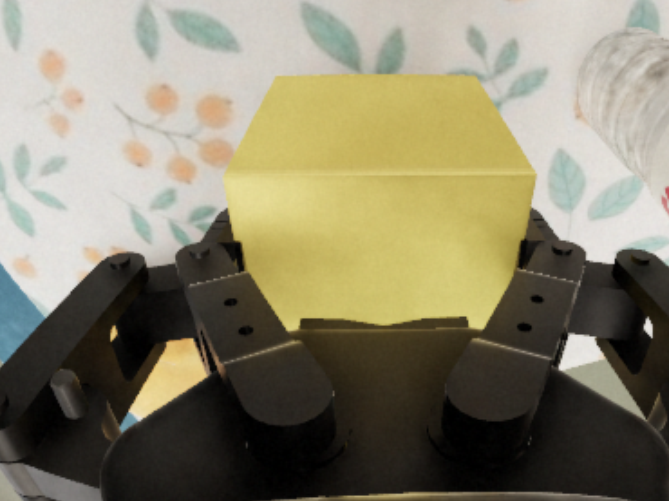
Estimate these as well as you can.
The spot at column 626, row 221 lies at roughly 29.0 cm from the camera.
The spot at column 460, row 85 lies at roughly 14.8 cm from the camera.
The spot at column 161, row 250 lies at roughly 33.1 cm from the camera.
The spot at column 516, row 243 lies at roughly 11.5 cm from the camera.
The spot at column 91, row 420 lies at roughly 7.6 cm from the camera.
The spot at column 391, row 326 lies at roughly 8.9 cm from the camera.
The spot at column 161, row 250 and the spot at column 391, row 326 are 27.5 cm apart.
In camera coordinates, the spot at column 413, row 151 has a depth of 11.4 cm.
